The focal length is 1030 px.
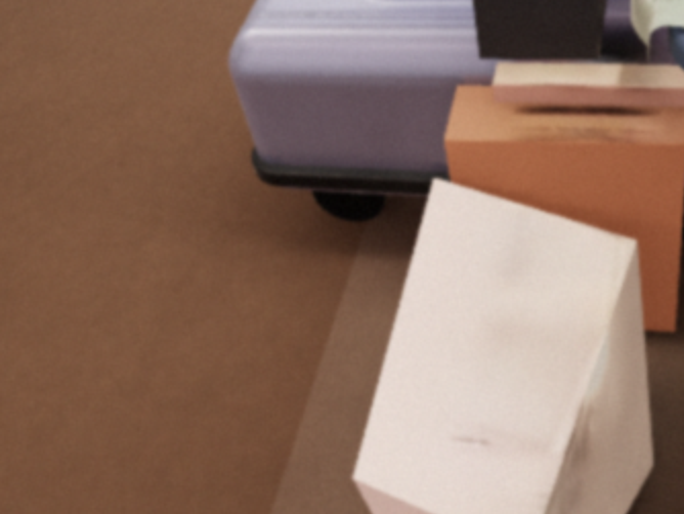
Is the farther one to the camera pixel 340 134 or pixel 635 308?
pixel 340 134

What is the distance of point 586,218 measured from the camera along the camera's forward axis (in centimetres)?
128.2

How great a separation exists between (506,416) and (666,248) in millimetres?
402

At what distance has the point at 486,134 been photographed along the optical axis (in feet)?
4.028

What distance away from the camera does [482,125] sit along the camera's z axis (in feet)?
4.063

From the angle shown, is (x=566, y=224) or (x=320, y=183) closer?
(x=566, y=224)

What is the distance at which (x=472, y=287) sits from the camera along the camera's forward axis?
1131 mm

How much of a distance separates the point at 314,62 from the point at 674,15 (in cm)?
71.2

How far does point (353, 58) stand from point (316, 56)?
5.1 cm

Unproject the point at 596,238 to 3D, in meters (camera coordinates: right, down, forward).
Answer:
(0.281, -0.020, 1.143)

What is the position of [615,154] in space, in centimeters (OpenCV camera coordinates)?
(31.4, -11.8, 119.2)

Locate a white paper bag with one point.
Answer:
[492,300]

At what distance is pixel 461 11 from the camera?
1354mm

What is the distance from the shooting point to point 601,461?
1087mm

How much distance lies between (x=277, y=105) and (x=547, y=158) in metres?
0.406

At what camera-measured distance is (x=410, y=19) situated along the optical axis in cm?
133.1

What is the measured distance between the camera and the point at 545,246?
1149 mm

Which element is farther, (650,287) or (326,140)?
(326,140)
